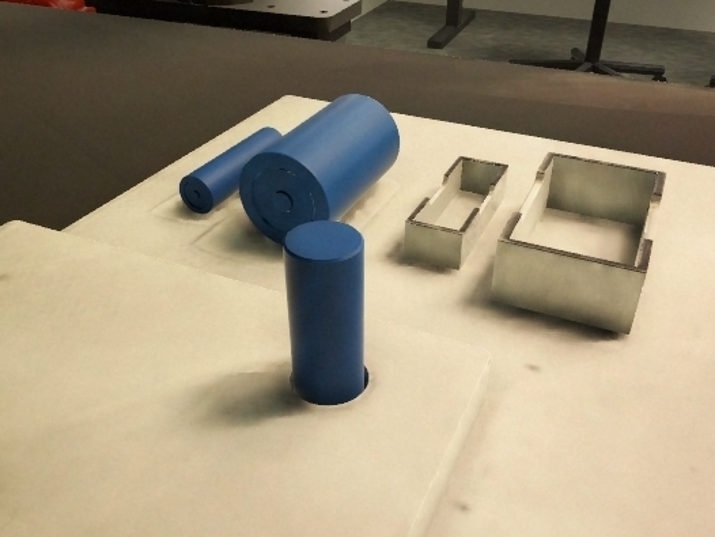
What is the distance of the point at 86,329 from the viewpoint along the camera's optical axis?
6.49 inches

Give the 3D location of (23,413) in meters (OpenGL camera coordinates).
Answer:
(-0.068, -0.030, -0.142)

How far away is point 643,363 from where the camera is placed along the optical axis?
0.570 feet

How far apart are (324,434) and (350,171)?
0.342ft

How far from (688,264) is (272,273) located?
0.131 m

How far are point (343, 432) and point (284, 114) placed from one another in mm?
215

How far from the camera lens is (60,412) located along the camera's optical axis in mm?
142

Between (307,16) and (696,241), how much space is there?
0.318 meters

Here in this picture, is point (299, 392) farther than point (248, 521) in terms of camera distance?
Yes

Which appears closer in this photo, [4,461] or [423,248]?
[4,461]

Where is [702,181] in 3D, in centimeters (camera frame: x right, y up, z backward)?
(13.5, 3.4, -26.3)

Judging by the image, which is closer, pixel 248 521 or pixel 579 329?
pixel 248 521

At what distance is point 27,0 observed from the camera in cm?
102.7

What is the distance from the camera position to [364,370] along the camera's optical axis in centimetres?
15.4

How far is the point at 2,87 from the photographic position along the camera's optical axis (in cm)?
37.3

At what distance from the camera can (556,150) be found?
0.288 meters

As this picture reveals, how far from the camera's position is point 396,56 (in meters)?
0.425
